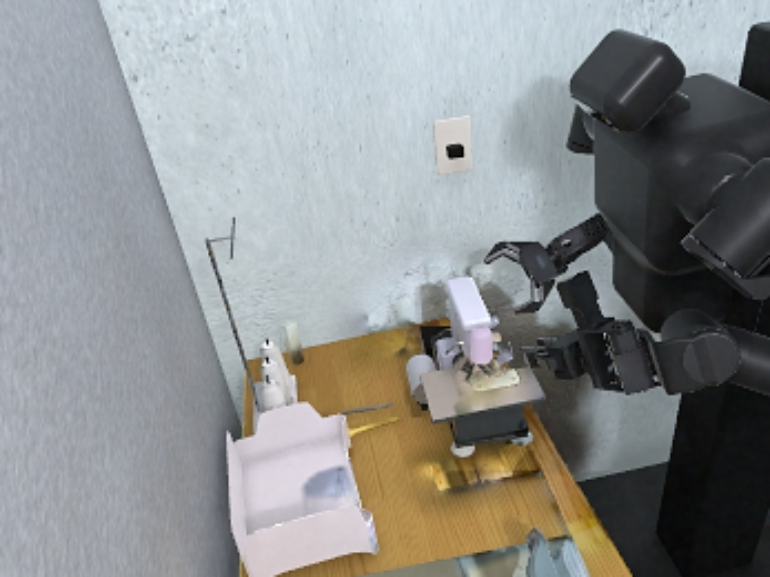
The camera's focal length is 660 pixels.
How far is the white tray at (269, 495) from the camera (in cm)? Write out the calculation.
Actual span ~ 20.8 cm
Edges: (231, 507), (352, 474)
Span in the image = sqrt((352 - 231)**2 + (507 - 474)**2) = 125 px
Distance = focal length * actual span / span in the image = 660 * 20.8 / 125 = 109.8 cm
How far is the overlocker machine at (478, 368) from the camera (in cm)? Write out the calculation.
Actual span ~ 20.0 cm
Edges: (422, 406), (510, 347)
Span in the image = sqrt((510 - 422)**2 + (406 - 347)**2) = 106 px
Distance = focal length * actual span / span in the image = 660 * 20.0 / 106 = 124.5 cm
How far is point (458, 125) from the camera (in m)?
1.279
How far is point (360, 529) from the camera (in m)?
0.976
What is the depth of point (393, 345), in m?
1.450
